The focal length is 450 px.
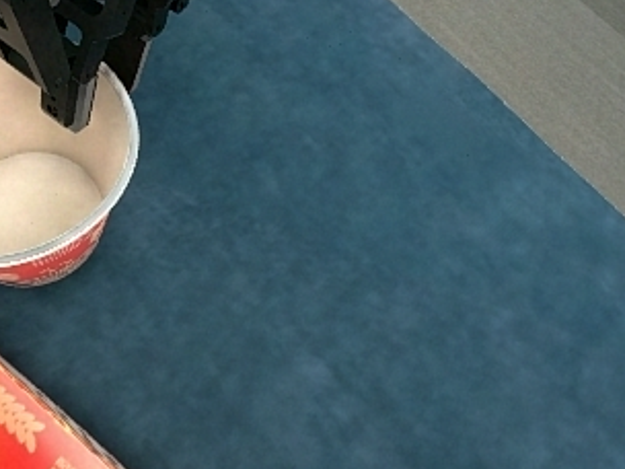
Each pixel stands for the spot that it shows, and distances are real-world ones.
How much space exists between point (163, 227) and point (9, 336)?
11.0 centimetres

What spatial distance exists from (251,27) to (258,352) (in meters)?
0.268

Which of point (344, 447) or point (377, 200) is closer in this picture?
point (344, 447)

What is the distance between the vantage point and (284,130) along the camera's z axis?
35.4cm

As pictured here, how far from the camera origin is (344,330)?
1.067 feet

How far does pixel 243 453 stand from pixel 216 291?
0.092m

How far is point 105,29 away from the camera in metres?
0.139

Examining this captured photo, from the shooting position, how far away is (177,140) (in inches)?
12.27

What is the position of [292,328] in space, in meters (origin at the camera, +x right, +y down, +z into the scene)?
(-0.018, 0.059, 0.310)

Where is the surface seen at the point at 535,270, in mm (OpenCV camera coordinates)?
(166, 23, 414)

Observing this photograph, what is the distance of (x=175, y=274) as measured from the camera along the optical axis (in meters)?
0.285

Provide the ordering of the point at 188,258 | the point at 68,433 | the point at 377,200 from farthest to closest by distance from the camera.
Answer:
the point at 377,200, the point at 188,258, the point at 68,433

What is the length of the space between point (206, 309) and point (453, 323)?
0.180 m

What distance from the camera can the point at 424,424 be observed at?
1.084ft

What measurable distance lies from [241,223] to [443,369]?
168 mm

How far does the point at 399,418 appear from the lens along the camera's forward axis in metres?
0.324

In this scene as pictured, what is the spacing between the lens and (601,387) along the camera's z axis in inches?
15.79

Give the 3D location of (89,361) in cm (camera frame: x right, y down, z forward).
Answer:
(-13.1, 7.3, 24.9)

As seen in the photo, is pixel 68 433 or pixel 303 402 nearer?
pixel 68 433

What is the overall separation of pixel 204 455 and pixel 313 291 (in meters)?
0.120

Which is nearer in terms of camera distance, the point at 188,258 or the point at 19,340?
the point at 19,340

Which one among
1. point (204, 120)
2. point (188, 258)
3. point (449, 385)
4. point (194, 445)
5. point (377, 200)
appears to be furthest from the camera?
point (377, 200)

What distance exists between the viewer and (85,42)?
0.470ft
